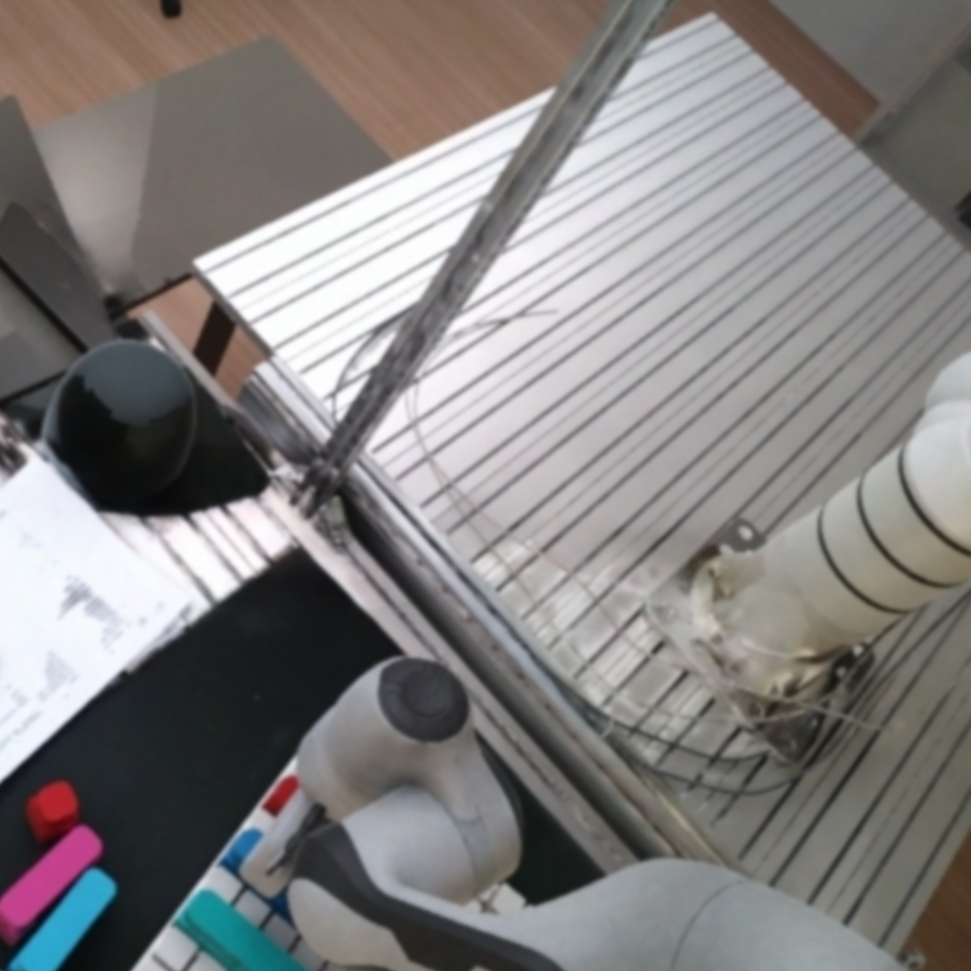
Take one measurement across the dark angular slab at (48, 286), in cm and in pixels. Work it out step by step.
True size ≈ 7.0 cm
Edges: (31, 303), (75, 261)
Size in pixels = √((75 − 31)² + (303 − 261)²) = 61 px
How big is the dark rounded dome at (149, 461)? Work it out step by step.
True size ≈ 20.1 cm
Edges: (74, 364), (192, 515)
Size in pixels = √((192 − 74)² + (515 − 364)²) = 192 px
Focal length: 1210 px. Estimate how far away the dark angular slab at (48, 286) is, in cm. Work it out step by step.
Depth = focal length × true size ÷ size in pixels = 1210 × 7.0 ÷ 61 = 138.9 cm
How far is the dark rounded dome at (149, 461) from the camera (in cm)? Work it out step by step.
Depth = focal length × true size ÷ size in pixels = 1210 × 20.1 ÷ 192 = 126.7 cm
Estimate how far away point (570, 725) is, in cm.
123.6
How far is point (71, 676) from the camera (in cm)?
113.6
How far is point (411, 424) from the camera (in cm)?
135.5
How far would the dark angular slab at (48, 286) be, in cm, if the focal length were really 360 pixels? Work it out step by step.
Depth = focal length × true size ÷ size in pixels = 360 × 7.0 ÷ 61 = 41.3 cm
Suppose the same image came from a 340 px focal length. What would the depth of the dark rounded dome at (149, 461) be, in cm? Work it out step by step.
Depth = focal length × true size ÷ size in pixels = 340 × 20.1 ÷ 192 = 35.6 cm
